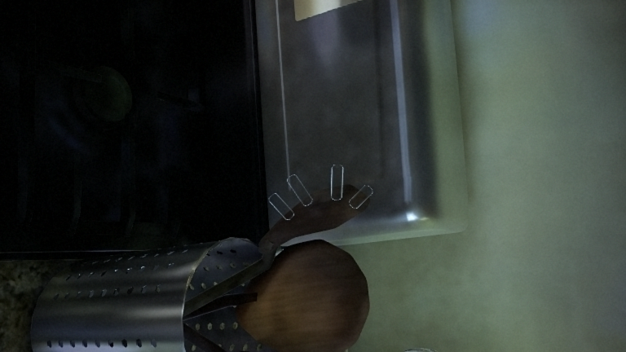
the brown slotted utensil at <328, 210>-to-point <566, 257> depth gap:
13.8 centimeters
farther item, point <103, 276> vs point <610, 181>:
point <610, 181>
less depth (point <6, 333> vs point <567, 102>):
point <6, 333>
